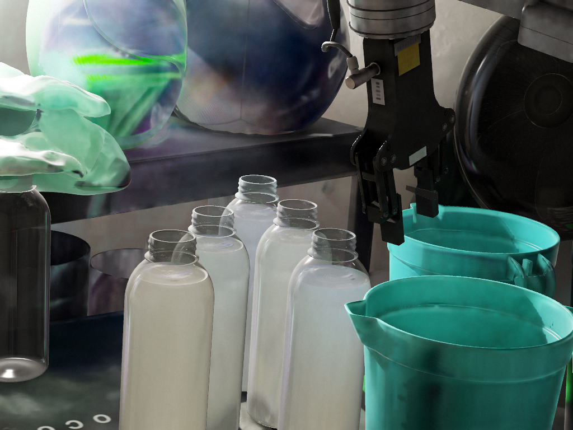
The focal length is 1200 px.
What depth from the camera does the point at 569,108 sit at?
1.800 meters

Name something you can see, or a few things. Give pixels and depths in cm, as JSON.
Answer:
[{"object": "green plastic bag", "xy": [83, 159], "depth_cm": 114.2}, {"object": "filled clear bottle", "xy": [175, 309], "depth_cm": 89.2}]

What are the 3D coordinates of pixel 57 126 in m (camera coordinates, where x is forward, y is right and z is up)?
(1.148, -0.219, 0.084)

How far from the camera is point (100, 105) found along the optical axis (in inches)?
47.10

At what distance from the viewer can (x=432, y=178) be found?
86.8 cm

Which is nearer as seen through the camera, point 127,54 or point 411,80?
point 411,80

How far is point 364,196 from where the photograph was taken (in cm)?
83.0

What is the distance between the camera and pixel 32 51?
1.347 meters

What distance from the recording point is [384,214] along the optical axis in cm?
82.5

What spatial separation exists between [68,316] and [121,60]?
30.7cm

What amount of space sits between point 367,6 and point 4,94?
0.478 m

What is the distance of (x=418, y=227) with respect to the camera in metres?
1.157

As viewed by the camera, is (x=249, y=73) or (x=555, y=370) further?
(x=249, y=73)

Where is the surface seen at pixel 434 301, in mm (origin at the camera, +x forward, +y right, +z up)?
(947, 117, -68)

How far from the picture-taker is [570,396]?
3.485 ft

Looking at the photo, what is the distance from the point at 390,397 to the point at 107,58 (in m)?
0.574

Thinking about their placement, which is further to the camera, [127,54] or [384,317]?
[127,54]

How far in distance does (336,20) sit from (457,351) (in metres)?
0.240
